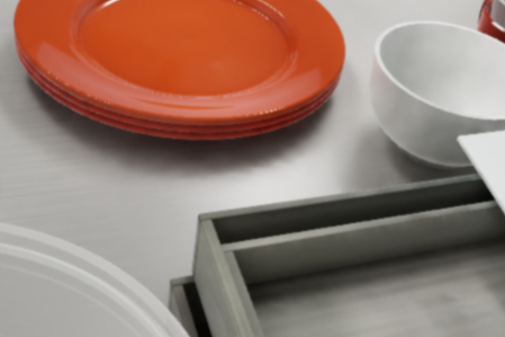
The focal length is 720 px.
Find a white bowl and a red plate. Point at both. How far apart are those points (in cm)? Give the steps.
White bowl: at (413, 83), depth ~ 59.7 cm
Red plate: at (138, 46), depth ~ 57.0 cm
Gap in the image plane ~ 22.1 cm
Depth gap = 59.7 - 57.0 = 2.7 cm
Total distance = sqrt(gap in the image plane**2 + depth gap**2) = sqrt(22.1**2 + 2.7**2) = 22.3 cm
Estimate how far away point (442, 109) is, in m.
0.482
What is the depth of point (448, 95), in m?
0.602
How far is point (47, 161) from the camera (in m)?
0.474
